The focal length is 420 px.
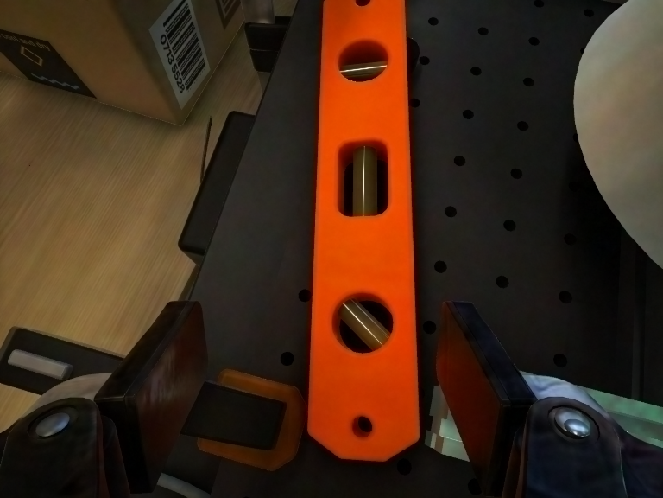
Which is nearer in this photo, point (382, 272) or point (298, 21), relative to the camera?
point (382, 272)

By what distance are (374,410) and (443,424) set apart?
0.023 meters

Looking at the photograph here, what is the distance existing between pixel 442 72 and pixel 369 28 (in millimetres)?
45

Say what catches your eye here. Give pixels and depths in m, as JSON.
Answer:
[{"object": "spirit level", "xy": [366, 87], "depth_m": 0.172}]

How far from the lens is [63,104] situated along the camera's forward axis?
36.1 centimetres

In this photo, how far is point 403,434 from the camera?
13.2 cm

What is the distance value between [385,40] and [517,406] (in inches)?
6.19

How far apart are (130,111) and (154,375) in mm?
341

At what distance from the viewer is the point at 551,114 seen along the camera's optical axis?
0.646 feet

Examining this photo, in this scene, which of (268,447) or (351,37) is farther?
(351,37)

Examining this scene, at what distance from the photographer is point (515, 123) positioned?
0.195 m

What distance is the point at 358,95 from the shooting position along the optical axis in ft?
0.564

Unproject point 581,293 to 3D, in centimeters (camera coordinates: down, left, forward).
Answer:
(1.8, -10.1, 17.0)

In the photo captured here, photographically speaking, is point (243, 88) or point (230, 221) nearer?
point (230, 221)

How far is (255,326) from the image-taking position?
0.586ft

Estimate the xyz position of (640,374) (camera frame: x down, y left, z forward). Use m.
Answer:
(0.045, -0.111, 0.151)

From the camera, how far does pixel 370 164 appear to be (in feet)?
0.549

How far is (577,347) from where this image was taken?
163 millimetres
